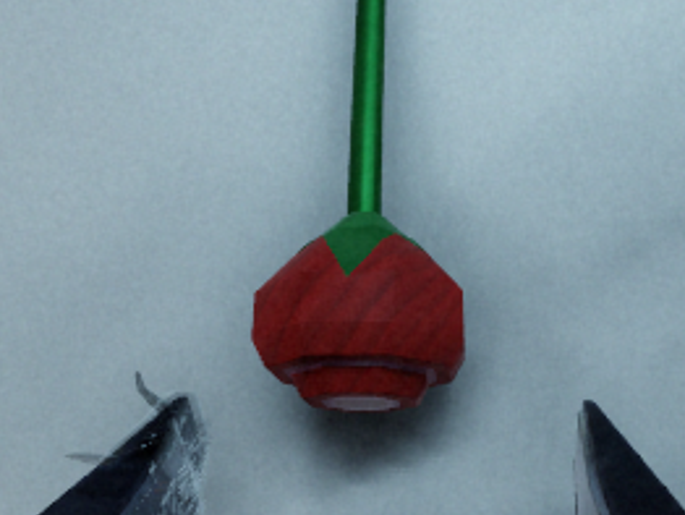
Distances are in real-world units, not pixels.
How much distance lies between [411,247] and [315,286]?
18 mm

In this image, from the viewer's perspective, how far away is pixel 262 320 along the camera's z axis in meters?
0.113

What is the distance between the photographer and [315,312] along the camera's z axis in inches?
4.13

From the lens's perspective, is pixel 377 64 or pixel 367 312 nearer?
pixel 367 312

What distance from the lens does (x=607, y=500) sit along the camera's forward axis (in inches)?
3.21

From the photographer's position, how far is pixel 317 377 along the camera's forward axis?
10.9 cm

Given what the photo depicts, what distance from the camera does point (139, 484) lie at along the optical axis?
92 millimetres

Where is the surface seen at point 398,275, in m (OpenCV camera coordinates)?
(0.007, 0.002, 0.106)

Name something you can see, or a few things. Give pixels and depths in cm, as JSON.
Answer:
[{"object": "rose", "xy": [406, 322], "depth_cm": 10.4}]

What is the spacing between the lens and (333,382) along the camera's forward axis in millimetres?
108

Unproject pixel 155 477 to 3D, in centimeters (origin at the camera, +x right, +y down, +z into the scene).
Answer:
(-2.3, 2.7, 9.4)

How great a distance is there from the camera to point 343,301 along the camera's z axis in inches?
4.13

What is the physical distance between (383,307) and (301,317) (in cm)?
1.1

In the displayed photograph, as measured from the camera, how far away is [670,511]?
7.7 centimetres

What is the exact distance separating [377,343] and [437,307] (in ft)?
0.035
